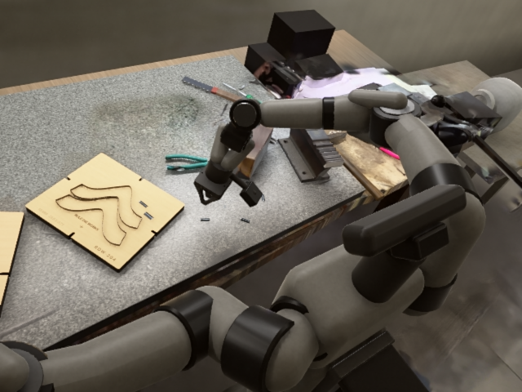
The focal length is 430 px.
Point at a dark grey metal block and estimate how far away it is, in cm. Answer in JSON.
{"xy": [303, 144], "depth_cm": 126.7}
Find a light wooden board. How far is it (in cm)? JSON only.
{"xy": [88, 203], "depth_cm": 99.0}
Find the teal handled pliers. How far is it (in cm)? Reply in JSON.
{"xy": [200, 166], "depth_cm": 115.9}
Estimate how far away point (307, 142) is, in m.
1.247
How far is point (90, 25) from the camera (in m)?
1.675
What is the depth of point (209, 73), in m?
1.486
